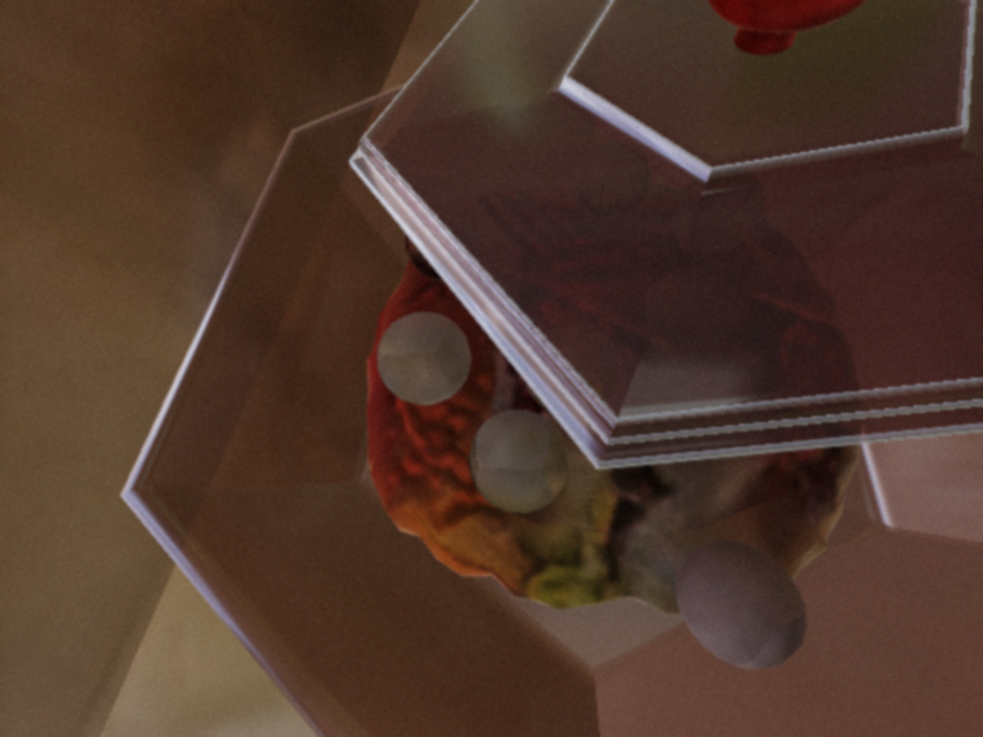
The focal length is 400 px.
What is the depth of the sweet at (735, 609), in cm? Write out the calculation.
Physical span ≈ 2.6 cm
Endpoints: (701, 643), (780, 565)
Span in the image = √((780 - 701)² + (643 - 565)²) = 111 px
Distance = focal length · physical span / span in the image = 400 · 2.6 / 111 = 9.4 cm
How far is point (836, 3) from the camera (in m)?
0.091
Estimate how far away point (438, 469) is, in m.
0.123
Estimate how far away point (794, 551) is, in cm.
10.5
